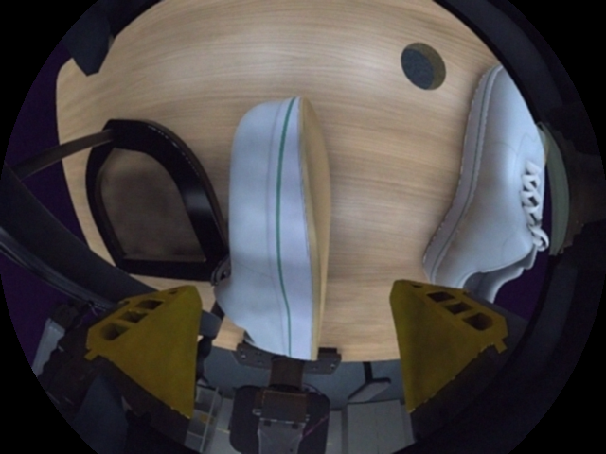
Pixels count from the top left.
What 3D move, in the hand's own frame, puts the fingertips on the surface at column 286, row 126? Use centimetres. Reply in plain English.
Go 0.3cm left, 7.1cm up and 3.8cm forward.

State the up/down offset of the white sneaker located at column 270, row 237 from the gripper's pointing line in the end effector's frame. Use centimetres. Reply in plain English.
That's 1.3cm up, gripper frame.

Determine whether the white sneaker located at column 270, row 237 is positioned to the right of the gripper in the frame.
no

